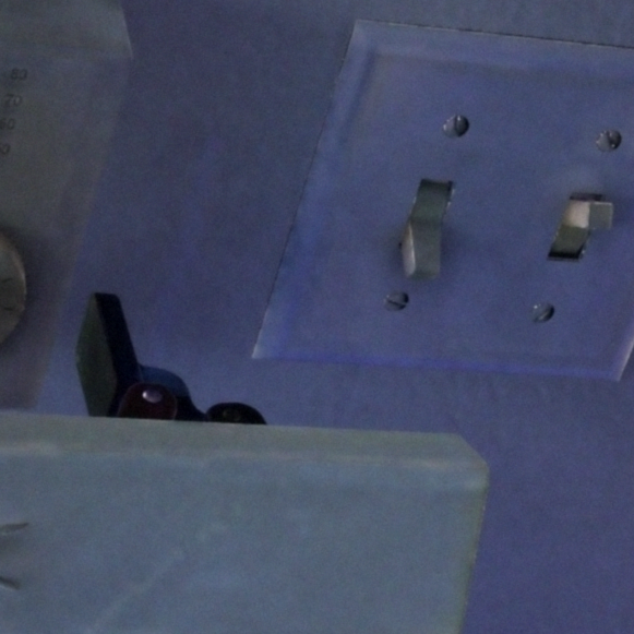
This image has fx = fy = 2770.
<question>Not the pixel distance, the real one: how far is the surface at (x=180, y=429) from the light switch toggle at (x=421, y=226)? Report lengths in millimeters.</question>
<answer>269 mm</answer>
<question>Not the pixel distance, the real one: how far is the surface at (x=66, y=452) from the surface at (x=608, y=393)? Report lengths in millimeters.</question>
<answer>368 mm</answer>
<question>Not the pixel distance, the real one: how far is the surface at (x=632, y=164) from the surface at (x=383, y=288)? Report lengths in millimeters.</question>
<answer>78 mm</answer>
<question>Not the pixel distance, the real one: how far is the surface at (x=350, y=88) from the surface at (x=88, y=304)? Report lengths in millimeters.</question>
<answer>99 mm</answer>
<question>For this image, determine the depth of the light switch toggle at (x=421, y=226). Report lengths in millimeters.</question>
<answer>765 mm</answer>
<question>Does the surface at (x=66, y=452) appear deeper in the image than the surface at (x=632, y=164)?</question>
<answer>No</answer>
<question>What's the camera depth reading for the surface at (x=180, y=429)? Report lengths in millimeters.</question>
<answer>506 mm</answer>
<question>Can you tell how far the surface at (x=608, y=393) is from the camera? Report lengths in millimeters.</question>
<answer>831 mm</answer>
